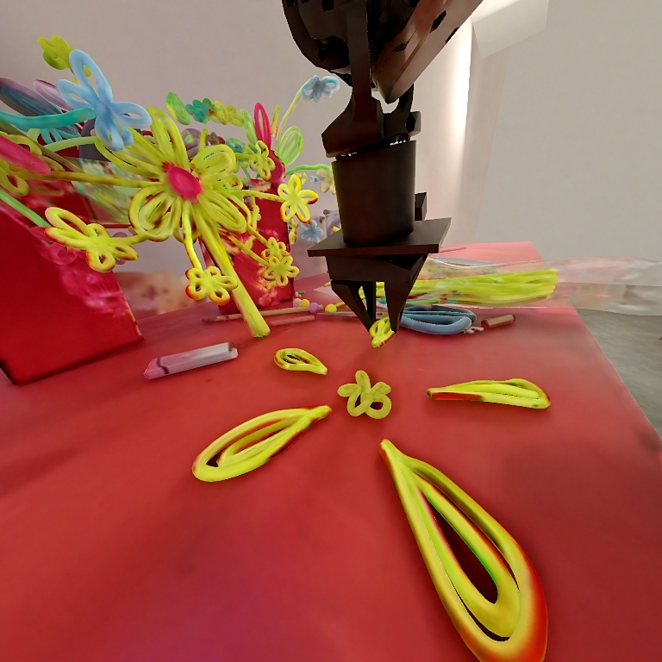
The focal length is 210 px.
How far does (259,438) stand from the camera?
132 millimetres

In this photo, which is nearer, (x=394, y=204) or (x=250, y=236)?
(x=394, y=204)

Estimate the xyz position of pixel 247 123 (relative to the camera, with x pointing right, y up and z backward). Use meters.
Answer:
(-0.119, 0.296, -0.304)

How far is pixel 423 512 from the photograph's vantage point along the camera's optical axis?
0.293 feet

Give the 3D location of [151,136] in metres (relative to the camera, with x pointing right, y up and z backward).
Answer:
(-0.238, 0.258, -0.282)

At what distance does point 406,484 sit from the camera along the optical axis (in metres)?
0.100

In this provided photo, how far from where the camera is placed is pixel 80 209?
0.233 metres

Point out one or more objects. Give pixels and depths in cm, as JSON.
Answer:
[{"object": "large yellow flower", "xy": [192, 194], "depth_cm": 23.2}, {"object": "clear plastic sleeve", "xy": [610, 279], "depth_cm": 22.6}, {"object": "yellow loop petal", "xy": [380, 338], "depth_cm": 20.5}, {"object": "white pink rectangular block", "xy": [178, 364], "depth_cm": 21.3}, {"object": "blue handled scissors", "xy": [446, 315], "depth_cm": 27.3}]

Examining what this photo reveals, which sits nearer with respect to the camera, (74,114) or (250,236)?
(74,114)

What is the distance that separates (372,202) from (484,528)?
6.85 inches

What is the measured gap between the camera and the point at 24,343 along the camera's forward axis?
21.3 cm

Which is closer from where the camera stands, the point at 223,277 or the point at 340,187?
the point at 340,187

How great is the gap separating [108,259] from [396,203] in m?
0.231

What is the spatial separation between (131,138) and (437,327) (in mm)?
340

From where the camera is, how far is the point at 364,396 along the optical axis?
15.4cm

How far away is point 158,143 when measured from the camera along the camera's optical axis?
0.220 m

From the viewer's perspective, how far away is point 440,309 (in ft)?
1.007

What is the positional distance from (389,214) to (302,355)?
0.474 ft
